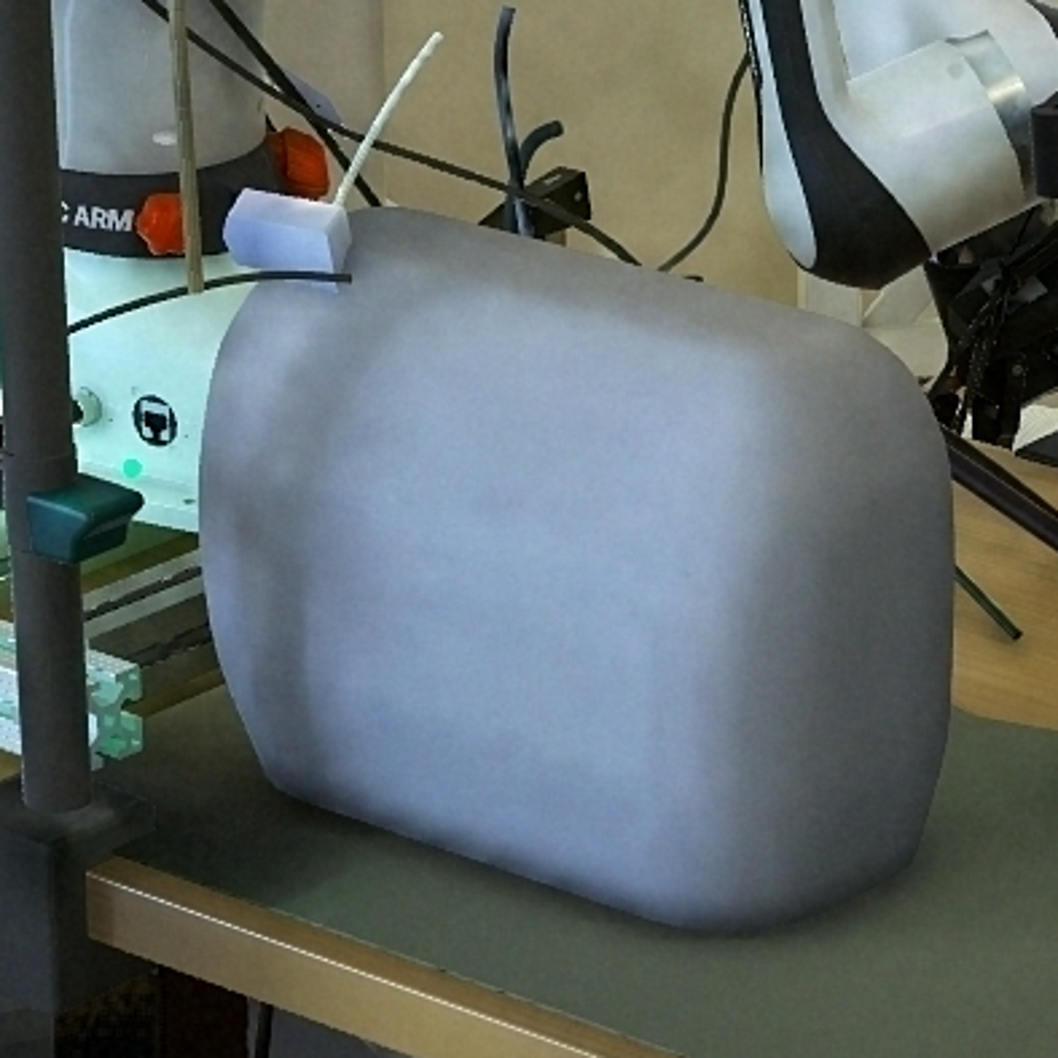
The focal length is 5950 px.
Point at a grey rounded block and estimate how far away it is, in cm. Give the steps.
Location: (575, 557)
Edge pixels: (198, 480), (952, 669)
Size in the image = √((952 − 198)² + (669 − 480)²) = 777 px
True size ≈ 31.6 cm
Distance = focal length × true size / size in the image = 5950 × 31.6 / 777 = 242.0 cm
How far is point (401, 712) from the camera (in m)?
2.344
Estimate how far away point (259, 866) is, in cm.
235.1
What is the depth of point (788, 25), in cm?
289.8
